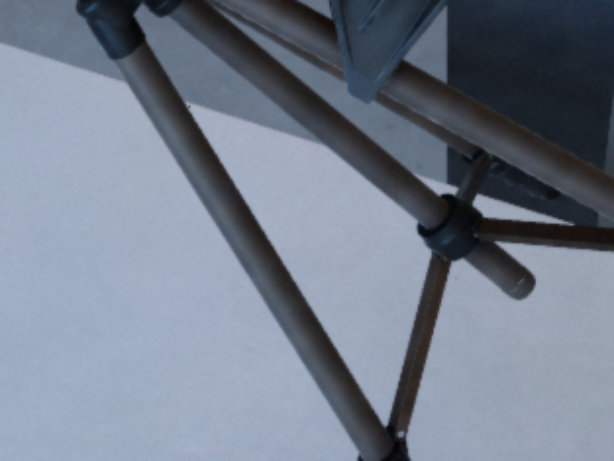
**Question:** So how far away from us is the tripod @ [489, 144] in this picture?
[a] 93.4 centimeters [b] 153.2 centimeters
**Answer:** [a]

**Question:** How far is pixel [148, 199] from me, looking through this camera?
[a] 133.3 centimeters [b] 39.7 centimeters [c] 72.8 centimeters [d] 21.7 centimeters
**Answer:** [a]

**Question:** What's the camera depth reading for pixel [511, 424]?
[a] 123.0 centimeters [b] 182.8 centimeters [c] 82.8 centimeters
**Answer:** [a]

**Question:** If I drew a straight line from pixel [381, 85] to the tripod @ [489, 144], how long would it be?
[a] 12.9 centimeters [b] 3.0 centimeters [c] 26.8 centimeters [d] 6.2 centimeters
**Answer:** [d]

